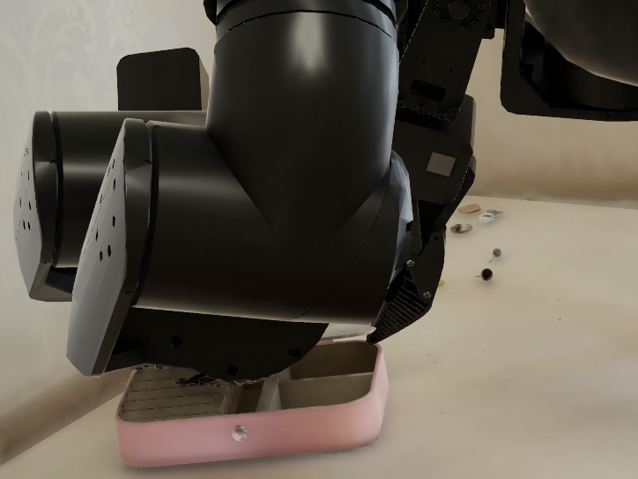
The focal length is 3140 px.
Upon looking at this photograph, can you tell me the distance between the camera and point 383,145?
1273mm

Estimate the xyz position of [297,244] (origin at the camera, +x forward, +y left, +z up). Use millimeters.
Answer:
(1266, 9, -2)

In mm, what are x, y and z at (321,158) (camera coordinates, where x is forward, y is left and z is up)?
(1254, -1, 32)

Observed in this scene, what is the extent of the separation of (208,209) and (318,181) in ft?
0.149

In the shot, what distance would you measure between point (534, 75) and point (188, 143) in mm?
567

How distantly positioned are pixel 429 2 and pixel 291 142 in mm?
503

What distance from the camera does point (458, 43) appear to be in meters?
1.754

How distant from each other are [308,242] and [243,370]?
127mm

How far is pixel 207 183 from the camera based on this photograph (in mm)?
1260

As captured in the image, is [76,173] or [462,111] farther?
[462,111]

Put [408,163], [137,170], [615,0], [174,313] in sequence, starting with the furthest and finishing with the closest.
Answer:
[408,163]
[615,0]
[174,313]
[137,170]

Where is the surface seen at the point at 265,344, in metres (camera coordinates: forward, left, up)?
(1.376, 0.023, -0.046)

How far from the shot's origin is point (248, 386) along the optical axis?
197.5cm

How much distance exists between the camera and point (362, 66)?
1.258m

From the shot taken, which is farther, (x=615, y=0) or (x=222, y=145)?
(x=615, y=0)

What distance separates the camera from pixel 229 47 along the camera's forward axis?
1268mm

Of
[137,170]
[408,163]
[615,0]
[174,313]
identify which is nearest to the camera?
[137,170]

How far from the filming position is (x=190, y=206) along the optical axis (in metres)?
1.257

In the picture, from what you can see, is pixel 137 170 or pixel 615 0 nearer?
pixel 137 170

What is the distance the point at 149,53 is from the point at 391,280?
0.466m

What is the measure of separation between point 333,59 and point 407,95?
52.5cm

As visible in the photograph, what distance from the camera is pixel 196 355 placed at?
4.497 feet

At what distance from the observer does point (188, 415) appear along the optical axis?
1.885 m
